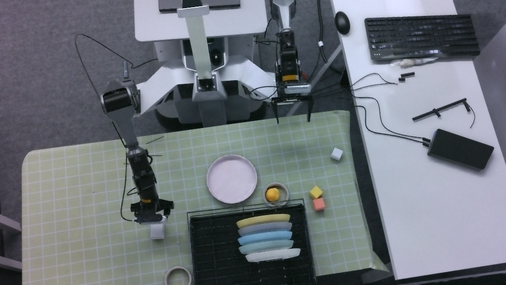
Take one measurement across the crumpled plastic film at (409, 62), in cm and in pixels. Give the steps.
True size ≈ 16.8 cm
Edge pixels: (390, 64), (432, 60)
Apparent size = √((432 − 390)² + (64 − 60)²) = 42 px
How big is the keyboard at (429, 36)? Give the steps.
True size ≈ 44.2 cm
Edge pixels: (367, 39), (475, 34)
Apparent size = √((475 − 367)² + (39 − 34)²) = 108 px
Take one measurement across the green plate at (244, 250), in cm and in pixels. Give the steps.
True size ≈ 17.6 cm
Edge pixels: (239, 250), (292, 243)
Apparent size = √((292 − 239)² + (250 − 243)²) = 53 px
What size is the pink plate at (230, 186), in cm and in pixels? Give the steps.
True size ≈ 18.4 cm
Edge pixels: (206, 179), (256, 179)
Apparent size = 256 − 206 = 50 px
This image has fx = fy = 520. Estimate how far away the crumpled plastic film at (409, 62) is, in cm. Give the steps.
Distance = focal length × true size ÷ apparent size = 520 × 16.8 ÷ 42 = 208.0 cm
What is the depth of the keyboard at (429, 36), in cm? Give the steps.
Distance = focal length × true size ÷ apparent size = 520 × 44.2 ÷ 108 = 212.8 cm
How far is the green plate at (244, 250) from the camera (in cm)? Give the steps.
Distance = focal length × true size ÷ apparent size = 520 × 17.6 ÷ 53 = 172.7 cm
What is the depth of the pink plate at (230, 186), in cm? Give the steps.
Distance = focal length × true size ÷ apparent size = 520 × 18.4 ÷ 50 = 191.4 cm
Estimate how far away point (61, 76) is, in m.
2.840
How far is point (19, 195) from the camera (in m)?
2.612
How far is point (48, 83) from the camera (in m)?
2.825
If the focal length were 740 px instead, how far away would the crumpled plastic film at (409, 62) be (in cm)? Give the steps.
Distance = focal length × true size ÷ apparent size = 740 × 16.8 ÷ 42 = 296.0 cm
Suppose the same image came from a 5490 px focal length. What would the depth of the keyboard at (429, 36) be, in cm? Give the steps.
Distance = focal length × true size ÷ apparent size = 5490 × 44.2 ÷ 108 = 2246.8 cm
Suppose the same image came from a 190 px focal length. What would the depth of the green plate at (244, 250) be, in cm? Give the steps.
Distance = focal length × true size ÷ apparent size = 190 × 17.6 ÷ 53 = 63.1 cm
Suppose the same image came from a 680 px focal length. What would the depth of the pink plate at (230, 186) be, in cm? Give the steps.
Distance = focal length × true size ÷ apparent size = 680 × 18.4 ÷ 50 = 250.2 cm
